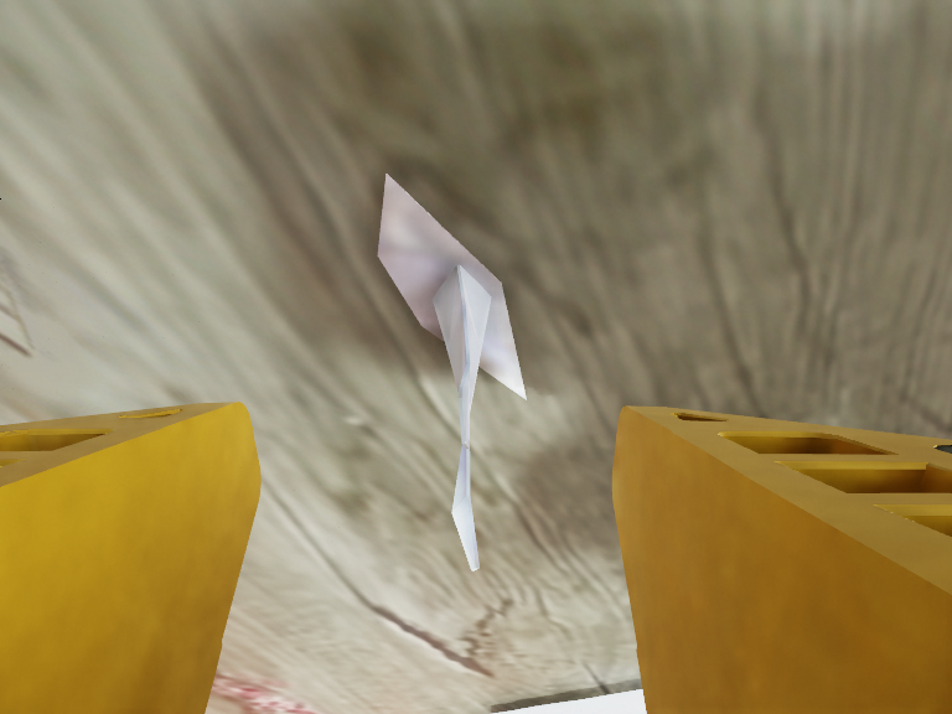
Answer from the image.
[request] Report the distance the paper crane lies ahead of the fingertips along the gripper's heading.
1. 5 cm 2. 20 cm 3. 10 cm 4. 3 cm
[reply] 1.
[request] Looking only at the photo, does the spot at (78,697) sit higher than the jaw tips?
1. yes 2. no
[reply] 2.
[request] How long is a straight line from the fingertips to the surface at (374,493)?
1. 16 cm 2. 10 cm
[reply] 2.
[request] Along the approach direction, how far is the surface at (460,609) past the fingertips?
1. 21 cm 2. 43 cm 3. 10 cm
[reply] 3.
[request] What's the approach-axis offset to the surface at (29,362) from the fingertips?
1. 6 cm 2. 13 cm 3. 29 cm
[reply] 1.
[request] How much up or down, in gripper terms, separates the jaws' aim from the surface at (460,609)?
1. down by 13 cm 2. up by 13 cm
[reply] 1.
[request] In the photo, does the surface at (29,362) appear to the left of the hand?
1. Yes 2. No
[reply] 1.
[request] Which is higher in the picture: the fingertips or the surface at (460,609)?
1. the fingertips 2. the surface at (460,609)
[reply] 1.
